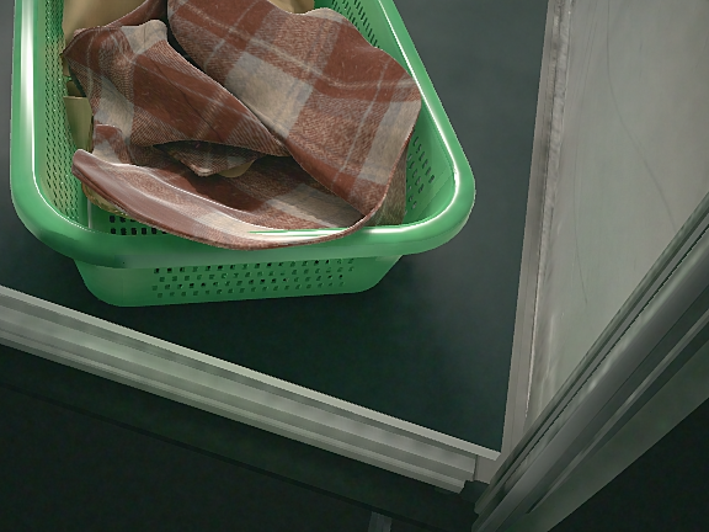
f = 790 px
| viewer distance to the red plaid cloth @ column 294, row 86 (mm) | 547 |
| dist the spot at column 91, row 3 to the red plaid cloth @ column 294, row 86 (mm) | 155 |
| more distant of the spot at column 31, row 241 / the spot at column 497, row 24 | spot at column 497, row 24 |
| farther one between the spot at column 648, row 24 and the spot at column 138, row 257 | spot at column 648, row 24 |
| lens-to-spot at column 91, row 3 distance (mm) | 546 |
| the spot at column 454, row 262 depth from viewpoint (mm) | 570 |
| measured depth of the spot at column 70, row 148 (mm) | 525 |
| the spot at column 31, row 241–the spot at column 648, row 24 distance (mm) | 486 |
